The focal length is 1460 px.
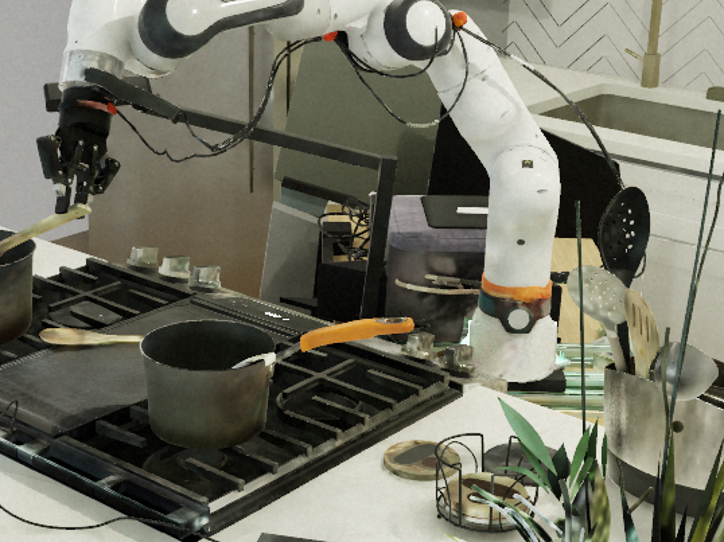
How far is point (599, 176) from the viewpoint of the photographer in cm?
329.2

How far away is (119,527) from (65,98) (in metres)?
0.651

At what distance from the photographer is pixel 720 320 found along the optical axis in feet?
11.018

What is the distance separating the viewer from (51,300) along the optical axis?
2385 millimetres

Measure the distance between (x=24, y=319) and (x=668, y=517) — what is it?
119.1 centimetres

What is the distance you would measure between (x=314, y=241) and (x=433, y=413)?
140.4 centimetres

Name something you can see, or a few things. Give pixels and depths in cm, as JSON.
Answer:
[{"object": "stovetop grate", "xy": [403, 386], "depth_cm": 199.6}, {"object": "silver skimmer spoon", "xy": [617, 316], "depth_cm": 171.2}]

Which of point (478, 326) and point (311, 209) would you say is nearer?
point (478, 326)

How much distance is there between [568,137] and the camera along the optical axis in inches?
136.67

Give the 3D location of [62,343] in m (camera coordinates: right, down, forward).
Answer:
(-0.432, 0.105, 2.082)

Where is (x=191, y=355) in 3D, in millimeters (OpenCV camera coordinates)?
(-223, 111, 1900)

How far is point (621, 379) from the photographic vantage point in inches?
69.05

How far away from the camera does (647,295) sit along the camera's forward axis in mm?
3462

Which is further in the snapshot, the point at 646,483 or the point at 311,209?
the point at 311,209

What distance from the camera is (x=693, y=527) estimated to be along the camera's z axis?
1146mm

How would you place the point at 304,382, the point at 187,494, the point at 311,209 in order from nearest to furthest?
1. the point at 187,494
2. the point at 304,382
3. the point at 311,209

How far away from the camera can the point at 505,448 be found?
6.166 ft

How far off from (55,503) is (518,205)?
90.9 cm
